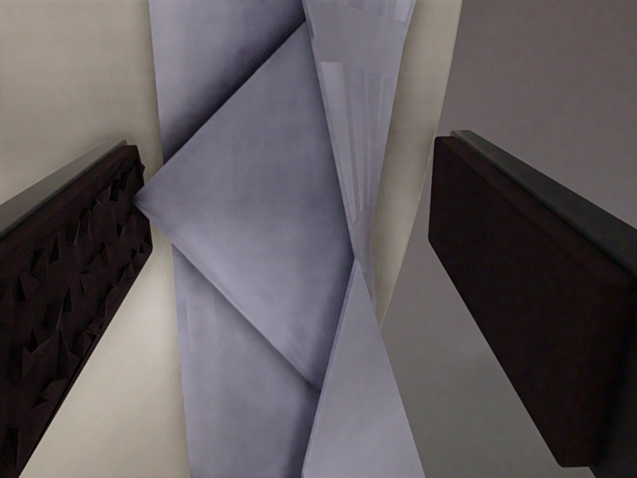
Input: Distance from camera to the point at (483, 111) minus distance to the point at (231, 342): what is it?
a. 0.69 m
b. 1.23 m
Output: a
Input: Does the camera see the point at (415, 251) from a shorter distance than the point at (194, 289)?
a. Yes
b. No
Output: b
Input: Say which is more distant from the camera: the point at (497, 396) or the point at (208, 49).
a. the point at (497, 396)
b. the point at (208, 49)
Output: a
